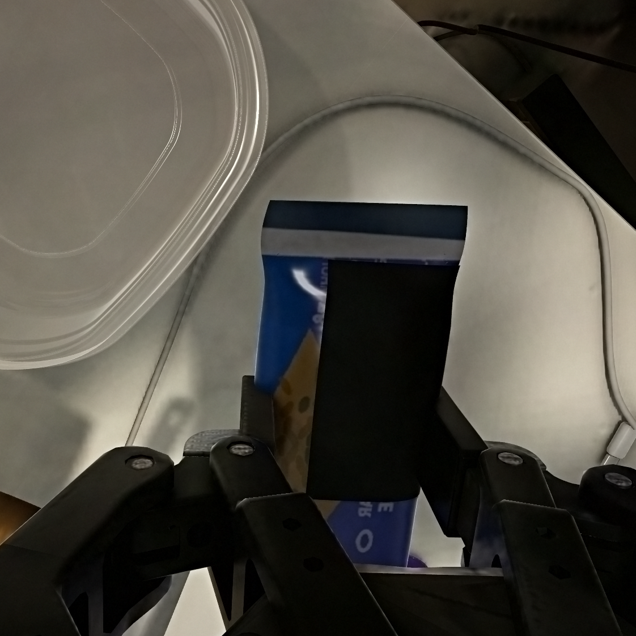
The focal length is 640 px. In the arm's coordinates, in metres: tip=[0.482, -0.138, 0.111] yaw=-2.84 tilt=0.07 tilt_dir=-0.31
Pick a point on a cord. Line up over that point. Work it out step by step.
Cord: pixel (626, 437)
Going straight down, the gripper lands at: (317, 305)
Offset right in the picture ≈ 0.144 m
Offset up in the picture ≈ -0.050 m
Picture right, in the arm's axes = (cos(yaw), sin(yaw)) = (cos(-2.84), sin(-2.84)) = (-0.955, -0.297)
Picture up, in the arm's axes = (-sin(yaw), cos(yaw)) = (0.297, -0.955)
Move = offset right × picture right + offset up × picture up = 0.144 × (-0.955, -0.297) + (-0.050) × (0.297, -0.955) = (-0.152, 0.005) m
Goal = tip + move = (0.482, -0.138) + (-0.152, 0.005) = (0.330, -0.133) m
Distance to move = √((-0.152)² + 0.005²) = 0.152 m
Already lined up (within 0.02 m)? 0.152 ≥ 0.02, so no
